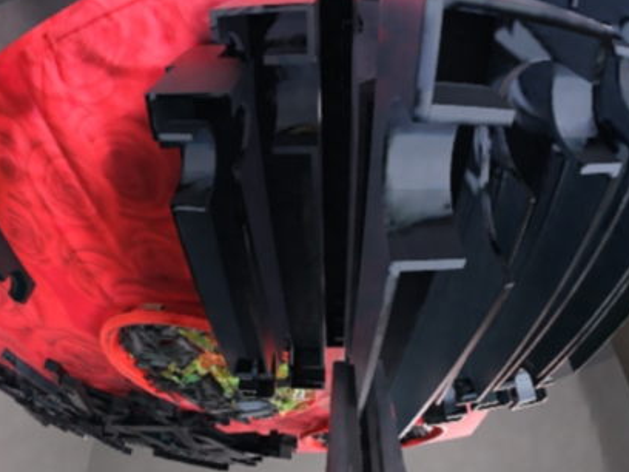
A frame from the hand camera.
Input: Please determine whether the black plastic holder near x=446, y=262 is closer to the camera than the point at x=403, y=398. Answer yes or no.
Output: yes
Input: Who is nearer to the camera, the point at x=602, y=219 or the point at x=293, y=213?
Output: the point at x=602, y=219
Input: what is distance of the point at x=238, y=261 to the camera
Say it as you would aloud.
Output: one hundred fifty-five millimetres
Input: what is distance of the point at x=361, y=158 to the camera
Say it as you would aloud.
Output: eighty-four millimetres
